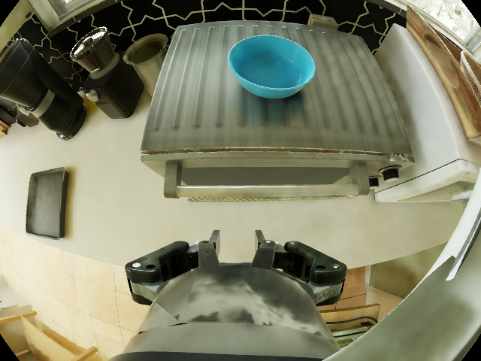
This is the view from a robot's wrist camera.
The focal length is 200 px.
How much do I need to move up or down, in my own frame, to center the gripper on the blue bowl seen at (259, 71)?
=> Up: 21.7 cm.
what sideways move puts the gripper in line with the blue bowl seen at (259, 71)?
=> Right: 3.1 cm.
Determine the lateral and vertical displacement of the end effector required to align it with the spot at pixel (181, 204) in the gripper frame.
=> Left: 14.4 cm, down: 1.5 cm.
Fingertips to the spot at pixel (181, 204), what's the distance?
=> 31.1 cm.
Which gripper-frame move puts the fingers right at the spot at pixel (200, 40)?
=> Left: 7.0 cm, up: 31.1 cm, forward: 11.0 cm.
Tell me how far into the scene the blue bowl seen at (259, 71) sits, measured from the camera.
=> 25.8 cm.
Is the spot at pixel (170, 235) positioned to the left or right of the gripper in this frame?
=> Left.
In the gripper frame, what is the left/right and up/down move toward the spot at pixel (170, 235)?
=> Left: 17.2 cm, down: 8.8 cm.
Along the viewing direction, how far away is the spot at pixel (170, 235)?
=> 45.4 cm.
